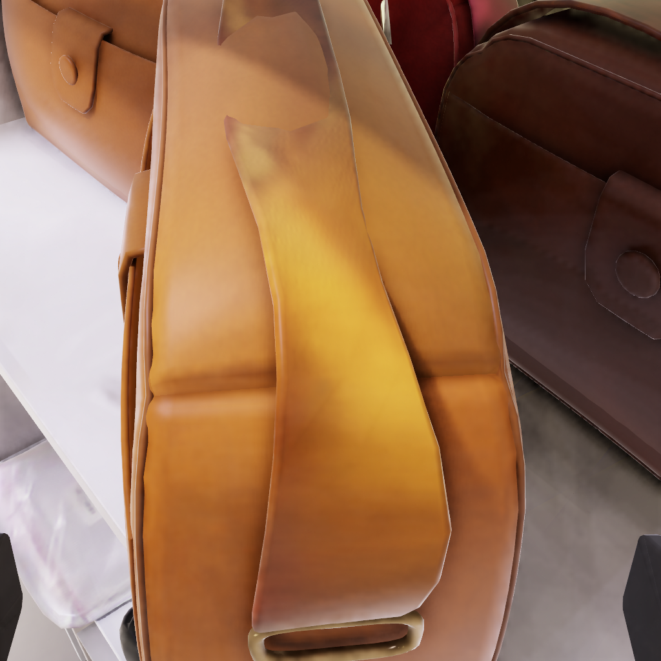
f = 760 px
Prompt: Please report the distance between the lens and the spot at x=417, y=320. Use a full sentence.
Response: Looking through the camera, the spot at x=417, y=320 is about 14.6 cm away.

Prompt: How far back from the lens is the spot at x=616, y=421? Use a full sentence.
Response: The z-distance from the camera to the spot at x=616, y=421 is 31.9 cm.

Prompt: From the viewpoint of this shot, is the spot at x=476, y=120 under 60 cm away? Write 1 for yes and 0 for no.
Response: 1

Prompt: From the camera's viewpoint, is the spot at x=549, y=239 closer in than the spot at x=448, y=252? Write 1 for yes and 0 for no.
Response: 0

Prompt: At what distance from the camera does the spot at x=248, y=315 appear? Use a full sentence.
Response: The depth of the spot at x=248, y=315 is 14.5 cm.

